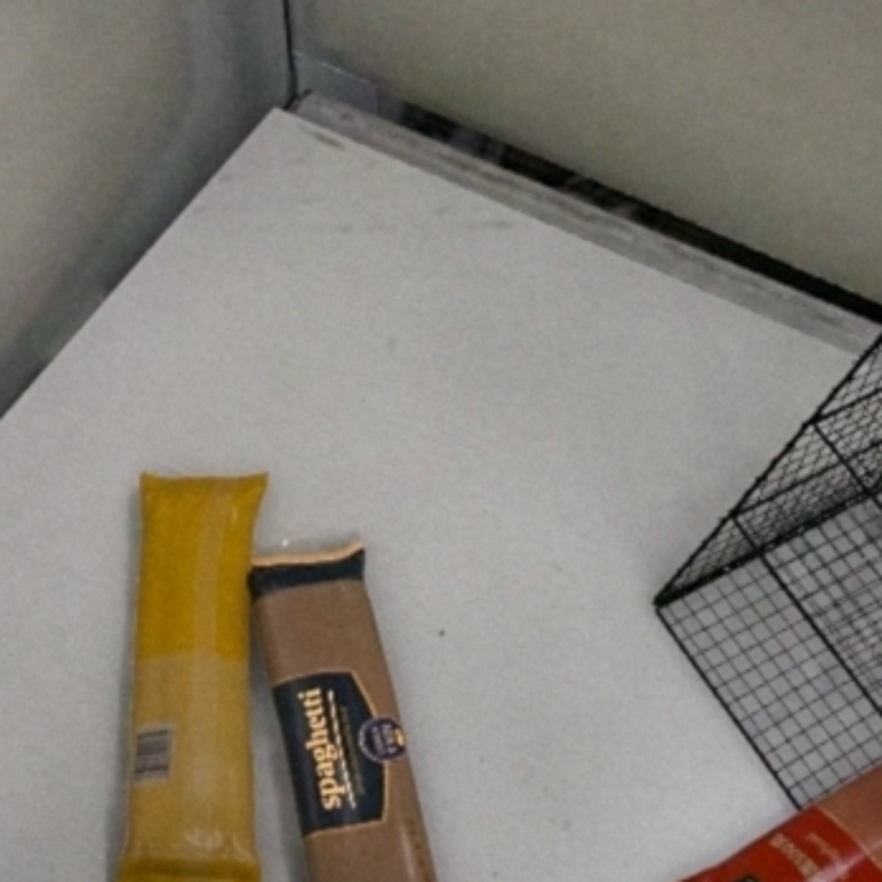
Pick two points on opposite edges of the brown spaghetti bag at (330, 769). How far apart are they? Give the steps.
Actual span ≈ 7.4 cm
Endpoints: (289, 779), (407, 752)
Apparent span = √((407 - 289)² + (779 - 752)²) = 121 px
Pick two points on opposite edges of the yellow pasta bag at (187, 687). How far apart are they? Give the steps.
Actual span ≈ 7.3 cm
Endpoints: (131, 687), (250, 689)
Apparent span = √((250 - 131)² + (689 - 687)²) = 119 px
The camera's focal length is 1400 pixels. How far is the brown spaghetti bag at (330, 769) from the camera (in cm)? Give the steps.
Depth = focal length × actual span / apparent span = 1400 × 7.4 / 121 = 85.6 cm
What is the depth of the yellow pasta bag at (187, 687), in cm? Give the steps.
Depth = focal length × actual span / apparent span = 1400 × 7.3 / 119 = 85.9 cm
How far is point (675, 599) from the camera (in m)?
0.93
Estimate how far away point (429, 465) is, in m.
0.98
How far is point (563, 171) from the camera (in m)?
1.21
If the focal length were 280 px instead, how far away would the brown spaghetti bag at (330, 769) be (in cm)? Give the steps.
Depth = focal length × actual span / apparent span = 280 × 7.4 / 121 = 17.1 cm
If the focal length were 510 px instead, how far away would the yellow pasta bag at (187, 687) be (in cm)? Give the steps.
Depth = focal length × actual span / apparent span = 510 × 7.3 / 119 = 31.3 cm
